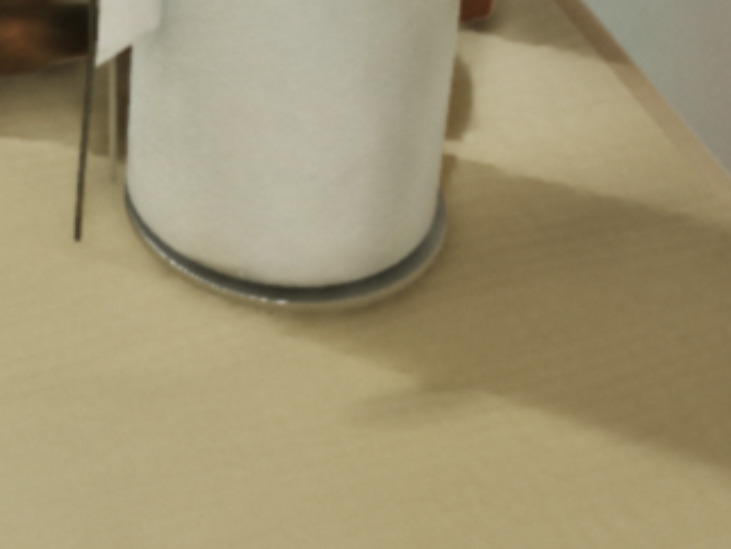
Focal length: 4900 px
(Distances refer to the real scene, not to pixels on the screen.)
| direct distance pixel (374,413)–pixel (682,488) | 0.12 metres |
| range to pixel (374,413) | 1.86 metres |
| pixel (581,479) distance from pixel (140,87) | 0.23 metres |
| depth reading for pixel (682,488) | 1.84 metres |
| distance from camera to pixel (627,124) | 2.01 metres |
